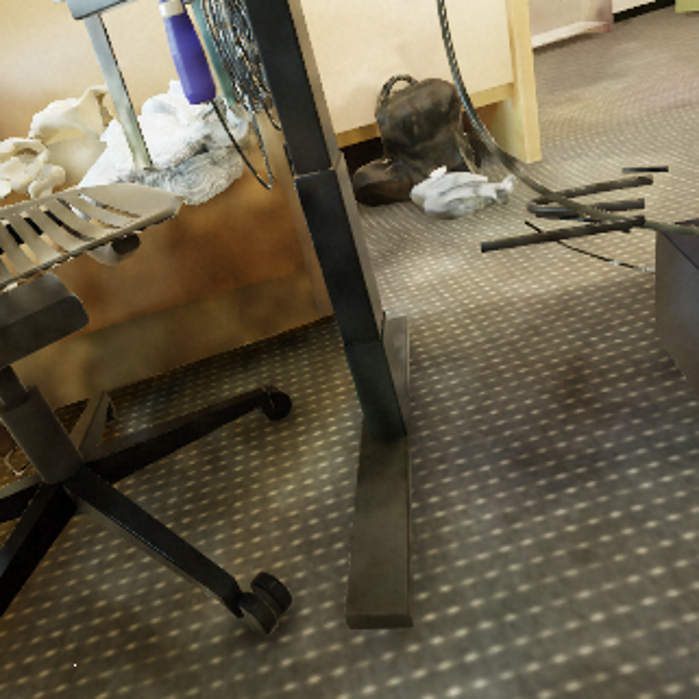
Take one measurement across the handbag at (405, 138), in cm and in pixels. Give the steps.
Actual span ≈ 29.4 cm
Edges: (385, 83), (421, 182)
Span in the image = √((421 − 385)² + (182 − 83)²) = 105 px
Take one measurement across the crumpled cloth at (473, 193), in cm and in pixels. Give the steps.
Actual span ≈ 27.4 cm
Edges: (412, 193), (513, 193)
Span in the image = 513 − 412 = 101 px
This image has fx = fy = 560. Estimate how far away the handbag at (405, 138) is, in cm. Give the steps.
Depth = focal length × actual span ÷ span in the image = 560 × 29.4 ÷ 105 = 156.8 cm
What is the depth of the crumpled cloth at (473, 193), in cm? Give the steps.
Depth = focal length × actual span ÷ span in the image = 560 × 27.4 ÷ 101 = 151.9 cm
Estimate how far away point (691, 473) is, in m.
0.631
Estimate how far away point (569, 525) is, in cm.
61.4
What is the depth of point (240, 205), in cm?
91.5
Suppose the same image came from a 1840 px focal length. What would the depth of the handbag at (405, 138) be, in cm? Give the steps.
Depth = focal length × actual span ÷ span in the image = 1840 × 29.4 ÷ 105 = 515.2 cm
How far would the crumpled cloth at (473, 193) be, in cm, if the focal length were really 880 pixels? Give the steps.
Depth = focal length × actual span ÷ span in the image = 880 × 27.4 ÷ 101 = 238.7 cm
